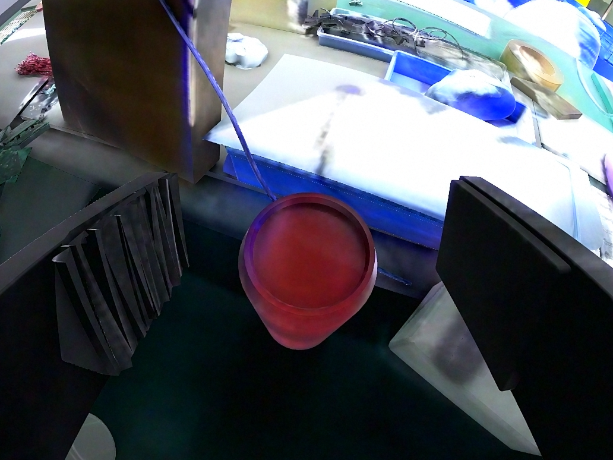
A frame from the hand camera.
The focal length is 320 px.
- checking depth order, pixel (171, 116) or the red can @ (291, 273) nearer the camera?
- the red can @ (291, 273)
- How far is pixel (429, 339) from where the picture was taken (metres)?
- 0.206 metres
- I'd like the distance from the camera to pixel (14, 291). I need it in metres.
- 0.030 metres
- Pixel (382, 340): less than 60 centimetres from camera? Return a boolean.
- true
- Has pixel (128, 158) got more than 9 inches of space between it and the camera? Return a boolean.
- true
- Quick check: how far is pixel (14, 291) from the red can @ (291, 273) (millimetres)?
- 93 millimetres
